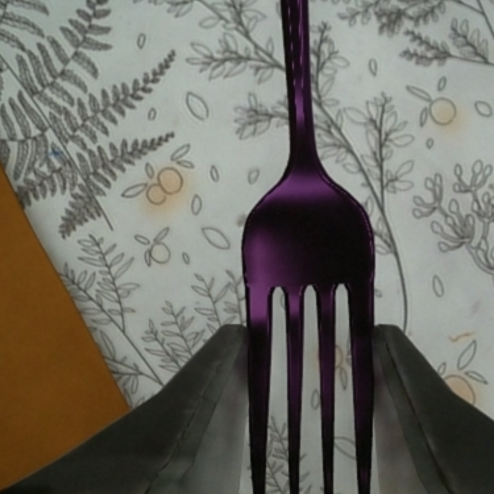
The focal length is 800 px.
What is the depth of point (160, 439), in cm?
9.1
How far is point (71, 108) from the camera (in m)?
0.268
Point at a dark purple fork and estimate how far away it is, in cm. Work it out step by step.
Position in the image: (333, 225)
Endpoints: (254, 206), (362, 206)
Apparent size = 362 − 254 = 108 px
Actual size ≈ 2.0 cm
Depth = focal length × actual size ÷ apparent size = 800 × 2.0 ÷ 108 = 14.8 cm
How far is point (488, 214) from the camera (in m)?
0.265
